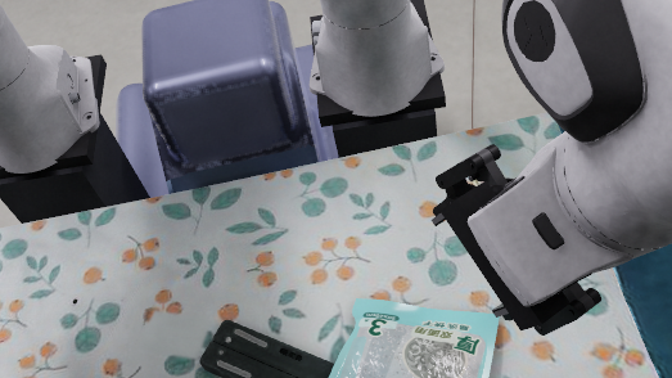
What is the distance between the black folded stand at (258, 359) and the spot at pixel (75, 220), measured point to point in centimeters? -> ~34.9 centimetres
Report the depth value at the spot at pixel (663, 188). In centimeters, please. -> ~38.7 centimetres
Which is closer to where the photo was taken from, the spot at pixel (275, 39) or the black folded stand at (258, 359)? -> the black folded stand at (258, 359)
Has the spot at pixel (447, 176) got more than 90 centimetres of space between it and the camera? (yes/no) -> no
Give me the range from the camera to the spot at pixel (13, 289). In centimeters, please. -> ~96.8 centimetres
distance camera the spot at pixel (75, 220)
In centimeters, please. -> ~102.0 centimetres
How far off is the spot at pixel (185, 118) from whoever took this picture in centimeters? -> ~114.6 centimetres
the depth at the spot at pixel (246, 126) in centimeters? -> ~118.1 centimetres
